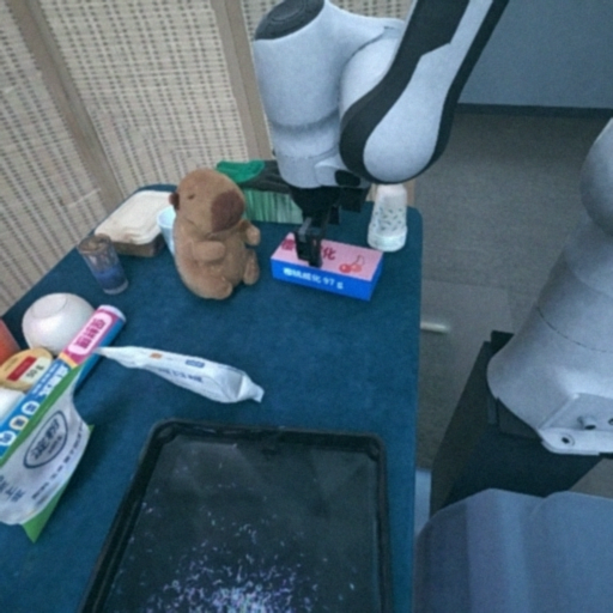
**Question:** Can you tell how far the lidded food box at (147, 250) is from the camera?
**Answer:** 75.4 centimeters, roughly.

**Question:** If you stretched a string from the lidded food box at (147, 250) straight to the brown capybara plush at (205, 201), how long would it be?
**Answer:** Looks like 25.3 centimeters.

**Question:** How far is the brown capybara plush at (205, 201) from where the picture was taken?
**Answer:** Around 56.3 centimeters.

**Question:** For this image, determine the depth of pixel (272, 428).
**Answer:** Looks like 46.3 centimeters.

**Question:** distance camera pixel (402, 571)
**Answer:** Roughly 38.7 centimeters.

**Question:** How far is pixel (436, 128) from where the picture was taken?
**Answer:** I'd estimate 33.7 centimeters.

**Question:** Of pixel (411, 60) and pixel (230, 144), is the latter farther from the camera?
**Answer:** yes

